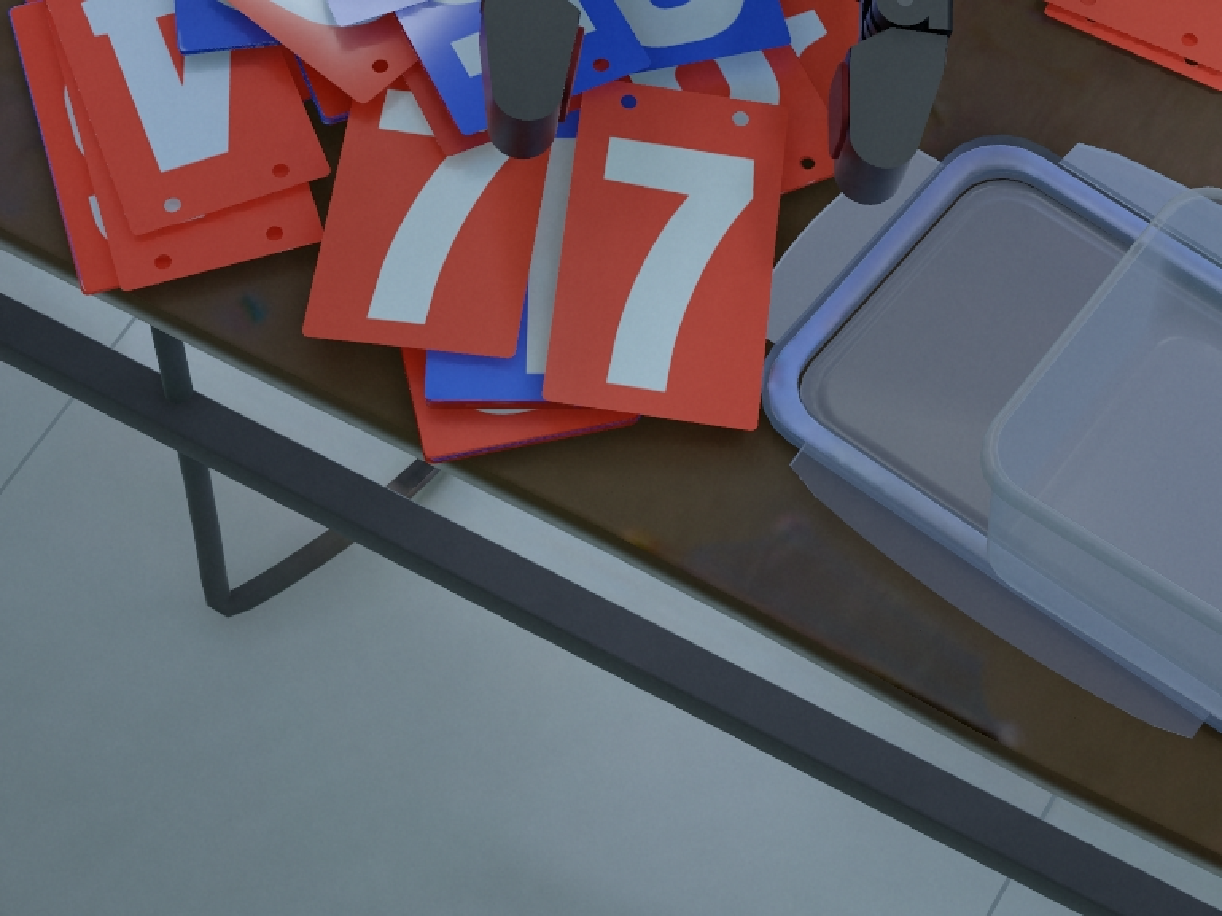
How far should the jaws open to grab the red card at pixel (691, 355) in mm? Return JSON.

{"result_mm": 78}

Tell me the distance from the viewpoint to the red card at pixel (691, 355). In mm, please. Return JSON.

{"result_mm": 1109}

